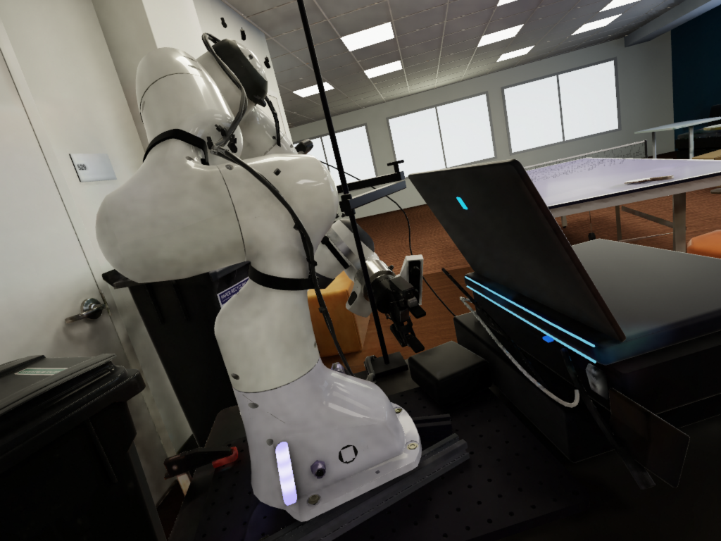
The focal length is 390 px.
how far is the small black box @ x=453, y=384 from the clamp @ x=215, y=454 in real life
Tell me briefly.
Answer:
The clamp @ x=215, y=454 and the small black box @ x=453, y=384 sit about 39.2 centimeters from each other.
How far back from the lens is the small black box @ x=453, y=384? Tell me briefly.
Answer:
From the viewpoint of this photo, the small black box @ x=453, y=384 is 62.3 centimeters away.
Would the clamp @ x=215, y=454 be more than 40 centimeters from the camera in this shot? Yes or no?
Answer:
yes
